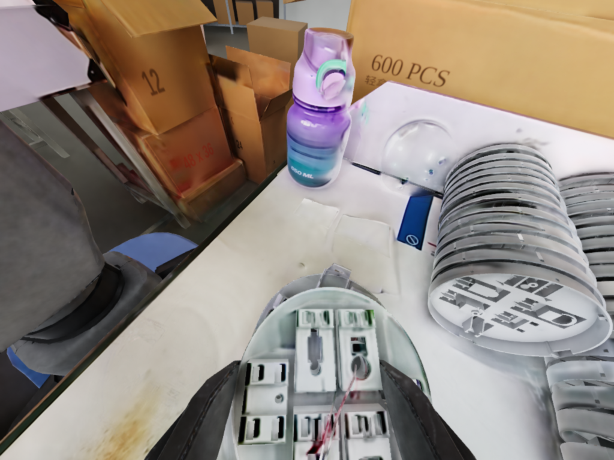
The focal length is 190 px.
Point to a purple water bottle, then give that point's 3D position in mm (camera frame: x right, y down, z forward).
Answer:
(324, 145), at (23, -110, 241)

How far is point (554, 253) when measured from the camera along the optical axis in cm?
15.2

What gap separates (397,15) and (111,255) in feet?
1.752

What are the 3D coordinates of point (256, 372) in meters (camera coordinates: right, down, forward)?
(-0.025, 0.071, 0.091)

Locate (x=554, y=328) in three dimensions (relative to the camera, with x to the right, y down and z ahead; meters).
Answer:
(0.208, 0.083, 0.155)

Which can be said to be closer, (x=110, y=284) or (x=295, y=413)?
(x=295, y=413)

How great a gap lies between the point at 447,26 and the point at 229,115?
109.5cm

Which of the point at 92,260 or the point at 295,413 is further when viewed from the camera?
the point at 92,260

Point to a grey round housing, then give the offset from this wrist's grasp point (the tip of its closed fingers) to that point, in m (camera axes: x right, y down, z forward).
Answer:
(518,281), offset (0.168, -0.032, 0.045)

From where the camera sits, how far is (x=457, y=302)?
0.183 metres

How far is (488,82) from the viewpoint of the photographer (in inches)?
10.43

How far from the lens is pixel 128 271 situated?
0.255 meters

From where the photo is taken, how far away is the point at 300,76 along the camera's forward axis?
0.200m

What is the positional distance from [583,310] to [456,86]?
315 millimetres

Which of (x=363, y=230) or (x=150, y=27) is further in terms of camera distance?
(x=150, y=27)

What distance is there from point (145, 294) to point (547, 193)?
1.557ft

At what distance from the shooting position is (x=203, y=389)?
0.251 ft

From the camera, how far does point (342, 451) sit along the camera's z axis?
87 mm

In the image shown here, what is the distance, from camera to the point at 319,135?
23.0 centimetres
